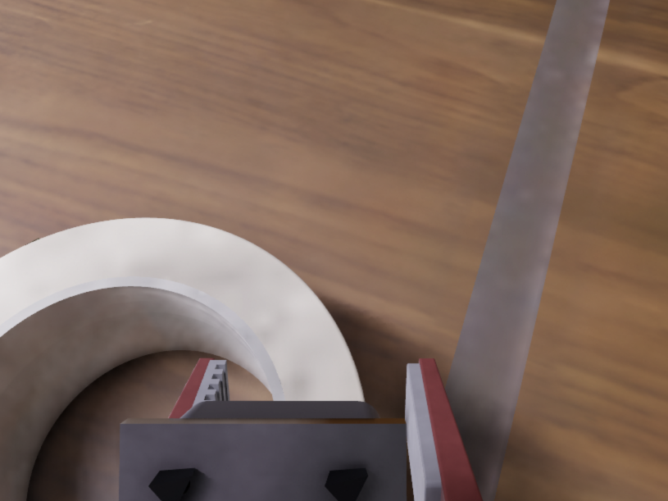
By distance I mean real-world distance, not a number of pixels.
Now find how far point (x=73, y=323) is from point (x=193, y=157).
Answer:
around 8.8 centimeters
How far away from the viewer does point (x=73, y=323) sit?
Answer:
around 16.6 centimeters
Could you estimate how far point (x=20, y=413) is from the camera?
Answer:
around 17.3 centimeters
